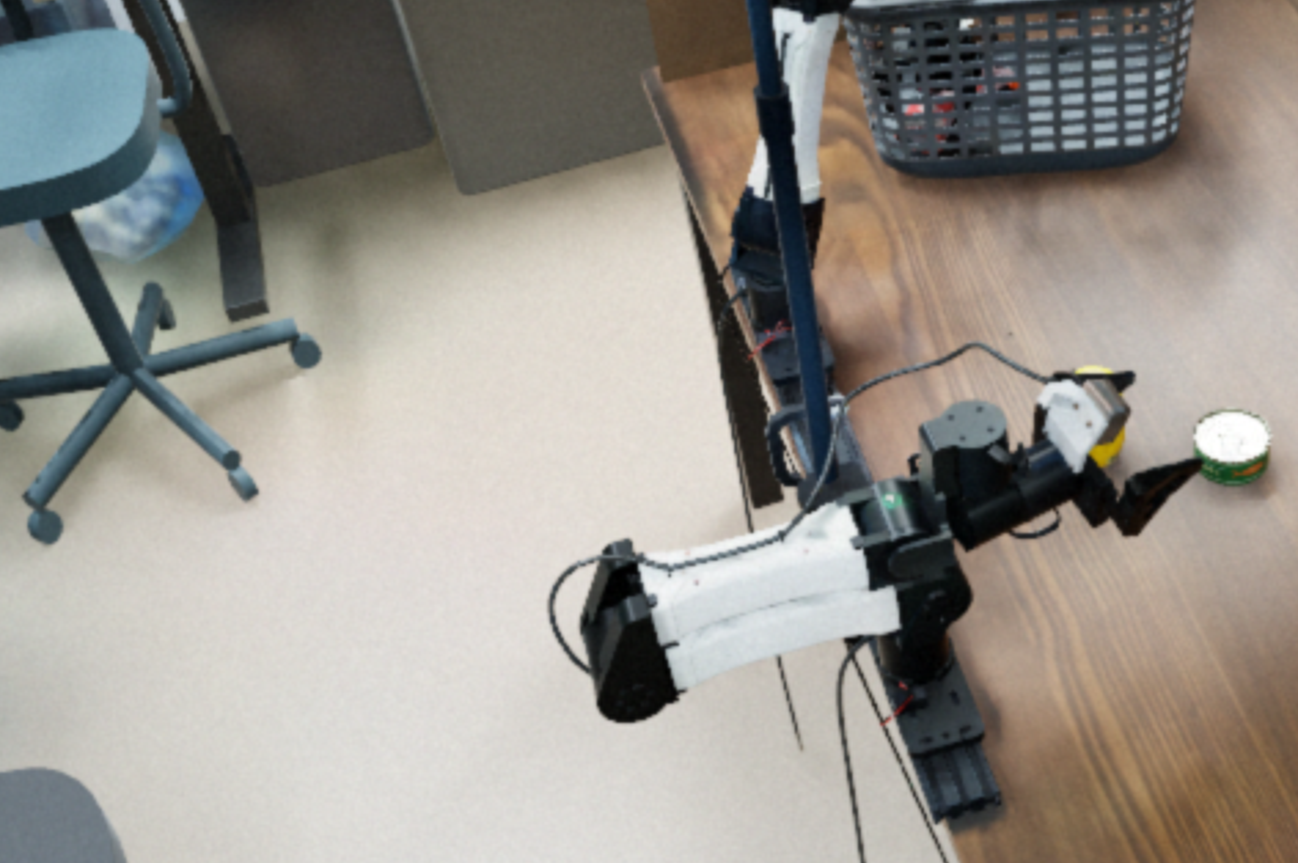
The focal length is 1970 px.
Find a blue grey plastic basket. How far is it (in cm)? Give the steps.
Location: (1120, 92)
Endpoints: (844, 25), (1193, 3)
Apparent size = sqrt((1193 - 844)^2 + (25 - 3)^2) = 350 px
Real size ≈ 37.9 cm
Depth = focal length * real size / apparent size = 1970 * 37.9 / 350 = 213.3 cm
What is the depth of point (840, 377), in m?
2.098
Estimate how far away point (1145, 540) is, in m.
1.886
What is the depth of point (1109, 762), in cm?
170.5
